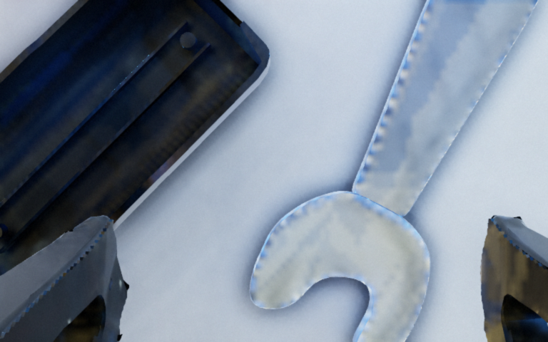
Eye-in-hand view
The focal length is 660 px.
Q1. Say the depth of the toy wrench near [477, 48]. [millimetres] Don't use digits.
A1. one hundred ninety-seven millimetres

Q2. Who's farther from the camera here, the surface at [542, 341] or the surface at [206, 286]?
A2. the surface at [206, 286]

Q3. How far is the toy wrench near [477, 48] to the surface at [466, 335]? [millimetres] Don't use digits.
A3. eighty-eight millimetres

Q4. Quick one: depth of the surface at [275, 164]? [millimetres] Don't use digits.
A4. two hundred five millimetres

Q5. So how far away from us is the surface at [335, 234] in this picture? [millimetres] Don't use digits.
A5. one hundred ninety-six millimetres

